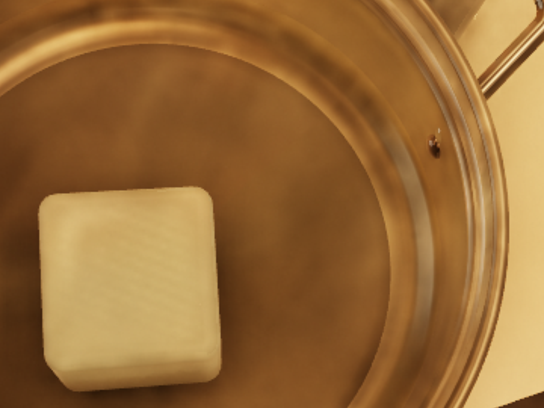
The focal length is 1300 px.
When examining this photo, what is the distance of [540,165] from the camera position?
21.5 centimetres

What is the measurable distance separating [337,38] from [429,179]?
0.086ft

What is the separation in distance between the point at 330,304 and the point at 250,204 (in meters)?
0.02

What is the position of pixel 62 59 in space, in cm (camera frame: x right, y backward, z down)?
(-3.4, -21.1, -2.3)

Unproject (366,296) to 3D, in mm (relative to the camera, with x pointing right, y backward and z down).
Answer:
(15, -202, 15)

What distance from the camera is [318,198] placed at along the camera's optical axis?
0.21 m

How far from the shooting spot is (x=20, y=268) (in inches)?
7.93

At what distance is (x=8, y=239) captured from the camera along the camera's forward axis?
0.665 ft

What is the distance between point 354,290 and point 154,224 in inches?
1.56

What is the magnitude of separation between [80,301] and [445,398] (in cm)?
5.1

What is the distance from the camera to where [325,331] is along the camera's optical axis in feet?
0.66

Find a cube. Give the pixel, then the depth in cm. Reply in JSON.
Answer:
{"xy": [147, 275], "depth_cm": 17.6}

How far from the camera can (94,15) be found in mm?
212

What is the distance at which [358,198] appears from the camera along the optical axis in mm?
207

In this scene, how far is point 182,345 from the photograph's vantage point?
173 millimetres
